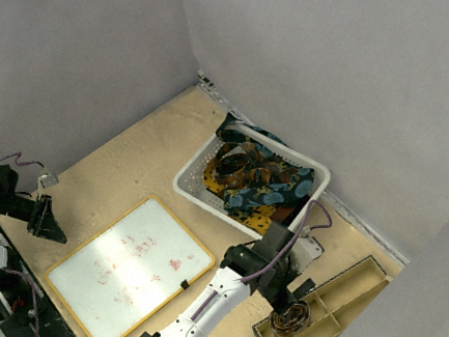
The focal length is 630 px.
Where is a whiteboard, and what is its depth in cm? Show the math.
Pixel: (120, 283)
Endpoints: (71, 315), (187, 228)
Span in pixels = sqrt((187 - 71)^2 + (315 - 228)^2) = 145 px
Real span ≈ 36.0 cm
Depth = focal length * real span / span in pixels = 630 * 36.0 / 145 = 156.4 cm
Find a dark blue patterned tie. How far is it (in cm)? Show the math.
Pixel: (303, 178)
Endpoints: (228, 213), (312, 168)
Span in pixels = sqrt((312 - 228)^2 + (213 - 168)^2) = 95 px
Real span ≈ 24.6 cm
Depth = focal length * real span / span in pixels = 630 * 24.6 / 95 = 163.1 cm
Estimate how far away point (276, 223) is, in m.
1.198
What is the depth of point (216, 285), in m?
1.110
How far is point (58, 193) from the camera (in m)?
1.780
